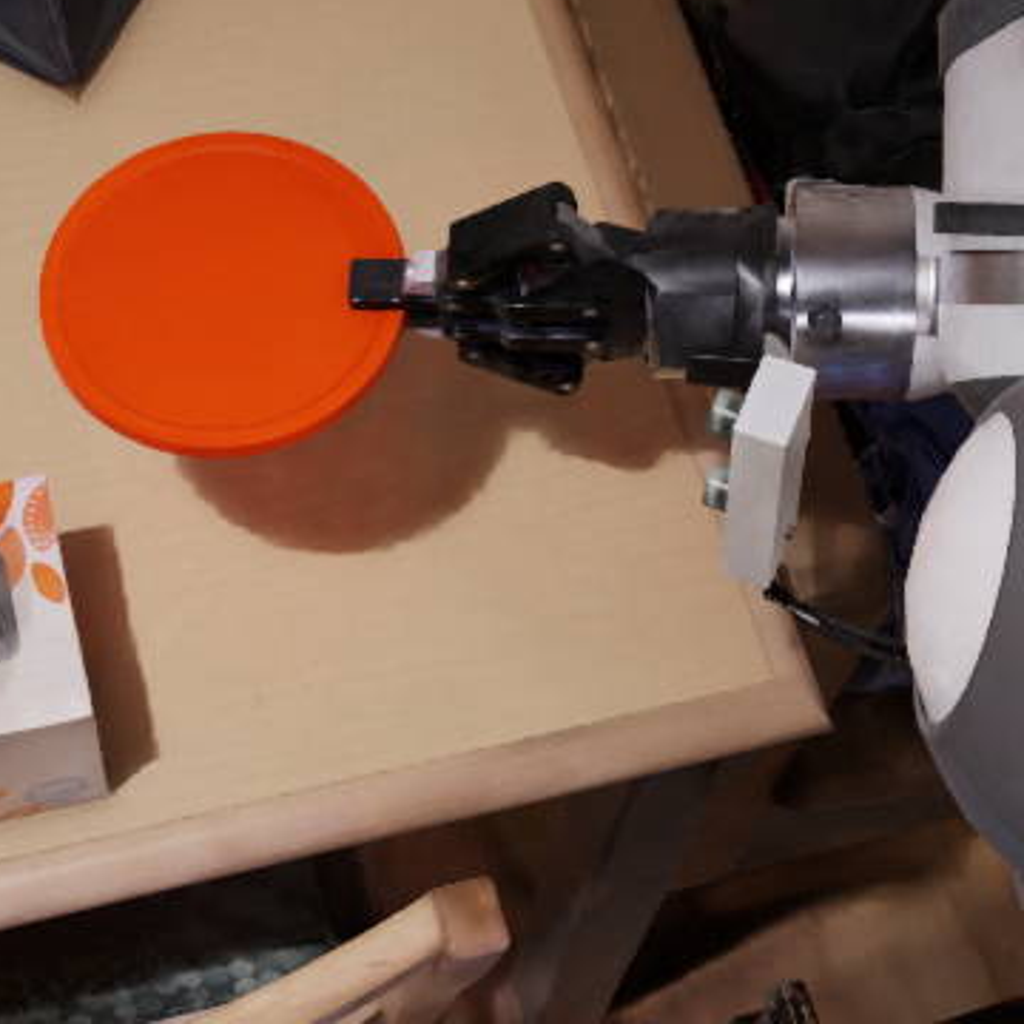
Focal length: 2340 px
<question>Could a parallel gripper set to 8 cm close around the red round disc? Write 1 for yes and 0 for no.</question>
<answer>0</answer>
<question>What's the range from the camera to the red round disc, in centimeters? Number only.</question>
<answer>98.7</answer>
